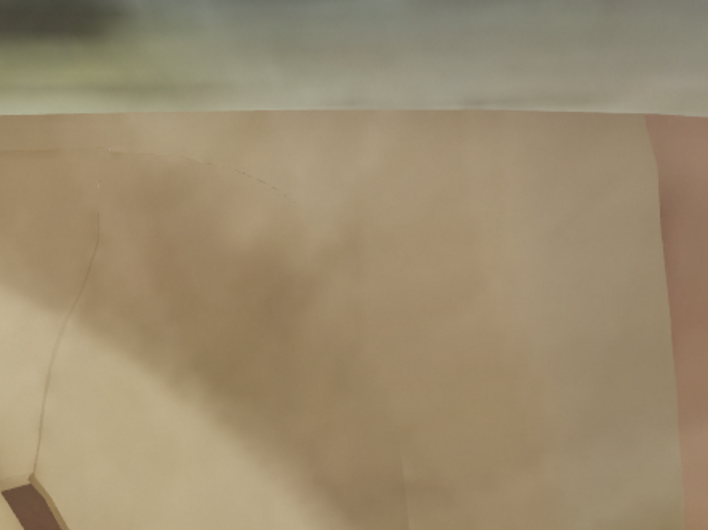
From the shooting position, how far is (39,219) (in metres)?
0.095

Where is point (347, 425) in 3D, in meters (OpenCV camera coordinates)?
(0.000, 0.010, 0.098)

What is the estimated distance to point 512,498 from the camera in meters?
0.102

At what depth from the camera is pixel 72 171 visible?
94 mm

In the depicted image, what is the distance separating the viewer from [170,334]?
9.6 centimetres

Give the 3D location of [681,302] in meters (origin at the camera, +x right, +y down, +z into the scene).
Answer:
(0.020, 0.002, 0.100)

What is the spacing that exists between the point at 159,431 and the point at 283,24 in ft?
0.206

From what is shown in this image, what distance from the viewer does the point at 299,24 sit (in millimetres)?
37

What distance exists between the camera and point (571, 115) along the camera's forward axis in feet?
0.314

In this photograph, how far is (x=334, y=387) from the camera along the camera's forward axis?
0.098 meters

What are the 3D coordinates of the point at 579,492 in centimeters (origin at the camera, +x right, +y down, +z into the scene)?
(1.4, 1.4, 10.2)

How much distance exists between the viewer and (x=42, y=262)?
0.095 m

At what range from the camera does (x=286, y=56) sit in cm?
3.8
